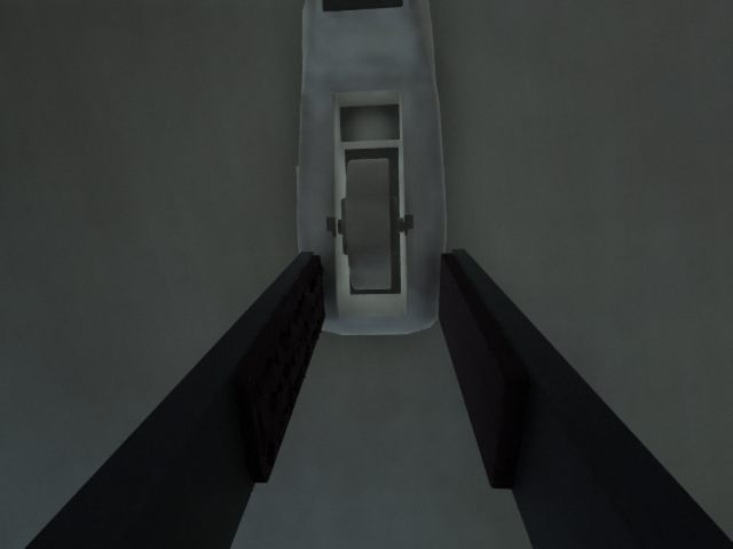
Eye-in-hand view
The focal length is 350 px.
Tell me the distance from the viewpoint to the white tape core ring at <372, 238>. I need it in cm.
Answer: Roughly 9.5 centimetres.
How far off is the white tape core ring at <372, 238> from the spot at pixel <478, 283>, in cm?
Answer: About 3.4 centimetres, straight-line.
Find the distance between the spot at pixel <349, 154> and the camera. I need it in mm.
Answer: Maybe 138 millimetres.
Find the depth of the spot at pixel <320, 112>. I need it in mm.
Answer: That's 112 millimetres.
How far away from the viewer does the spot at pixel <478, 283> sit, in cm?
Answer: 7.1 centimetres from the camera.
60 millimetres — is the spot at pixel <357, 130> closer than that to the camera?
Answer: no
